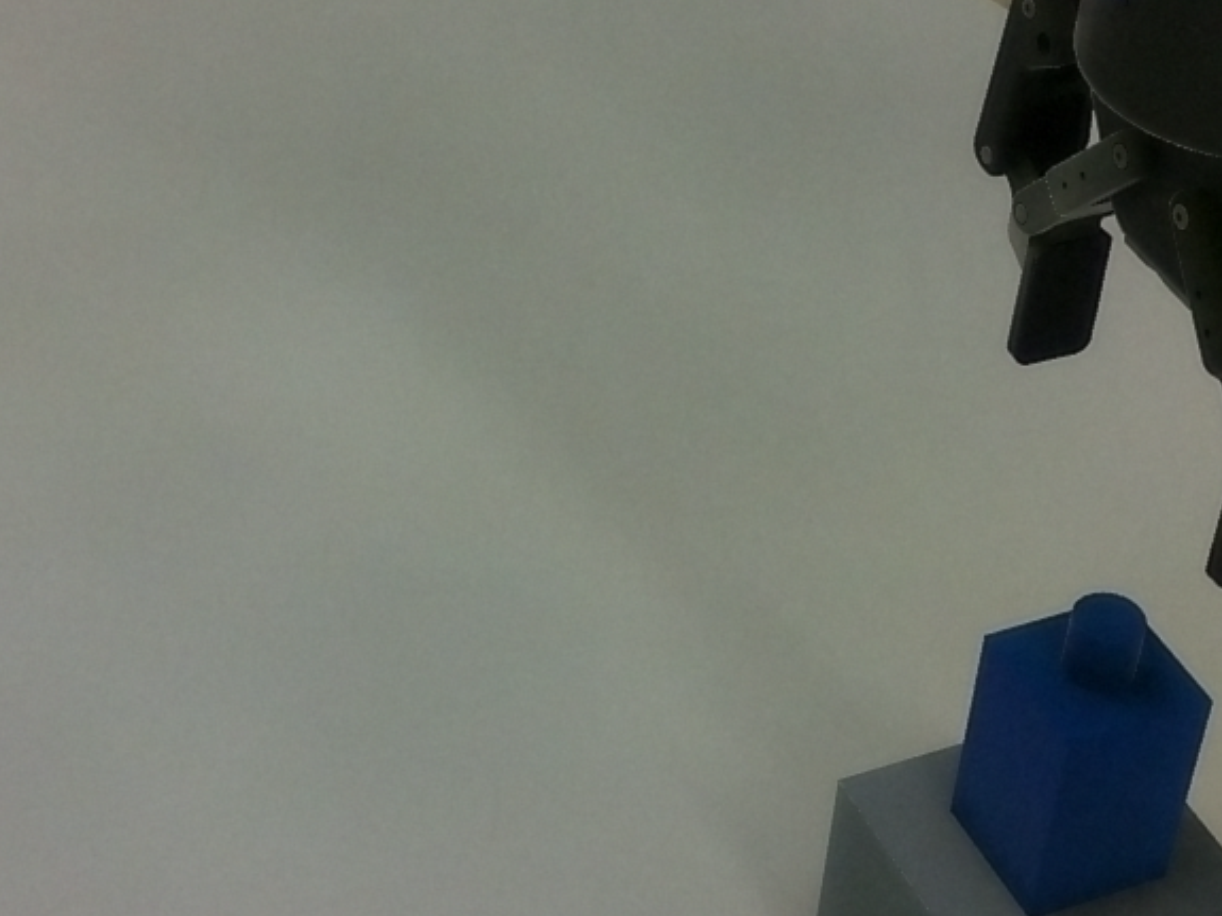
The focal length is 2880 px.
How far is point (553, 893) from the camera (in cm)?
90.4
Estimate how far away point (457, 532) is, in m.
1.034
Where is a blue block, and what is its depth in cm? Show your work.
Position in the image: (1108, 770)
Endpoints: (965, 734), (1192, 780)
Size in the image = √((1192 - 965)² + (780 - 734)²) = 232 px
Real size ≈ 6.2 cm
Depth = focal length × real size / size in the image = 2880 × 6.2 / 232 = 77.0 cm
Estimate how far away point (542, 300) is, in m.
1.140
